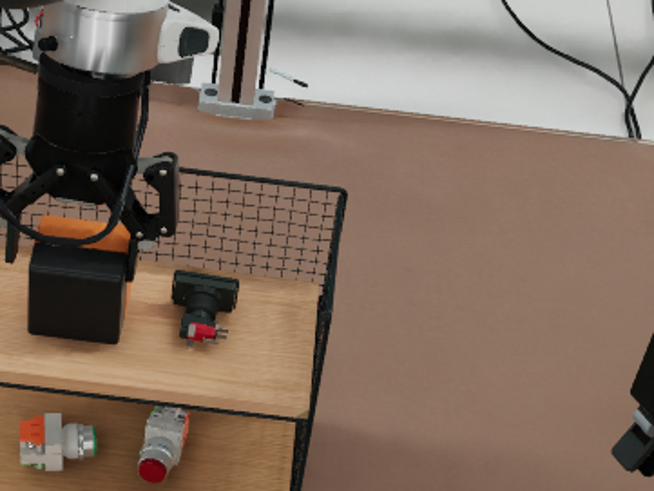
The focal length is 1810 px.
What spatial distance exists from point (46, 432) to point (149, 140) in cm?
49.6

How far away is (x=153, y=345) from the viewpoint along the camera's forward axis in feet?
4.64

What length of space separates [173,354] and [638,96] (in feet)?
2.88

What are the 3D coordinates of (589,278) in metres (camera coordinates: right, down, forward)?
(0.262, 0.033, 1.810)

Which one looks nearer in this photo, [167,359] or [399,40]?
[167,359]

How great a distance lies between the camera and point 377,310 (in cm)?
173.1

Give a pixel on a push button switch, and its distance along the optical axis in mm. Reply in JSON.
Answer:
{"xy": [167, 437], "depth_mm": 1496}

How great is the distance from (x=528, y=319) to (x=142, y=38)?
610 millimetres

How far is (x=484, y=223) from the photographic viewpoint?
6.100ft

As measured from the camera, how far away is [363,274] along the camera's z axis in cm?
177.1

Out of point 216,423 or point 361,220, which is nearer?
point 216,423

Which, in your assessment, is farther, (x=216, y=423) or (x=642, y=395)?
(x=216, y=423)

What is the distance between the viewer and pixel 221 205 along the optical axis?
72.01 inches

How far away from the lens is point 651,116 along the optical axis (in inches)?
81.36

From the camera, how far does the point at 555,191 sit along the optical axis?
6.298ft

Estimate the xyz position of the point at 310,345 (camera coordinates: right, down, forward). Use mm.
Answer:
(-13, 79, 1437)

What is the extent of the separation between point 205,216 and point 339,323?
19.7cm

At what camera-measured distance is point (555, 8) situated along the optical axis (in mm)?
2232
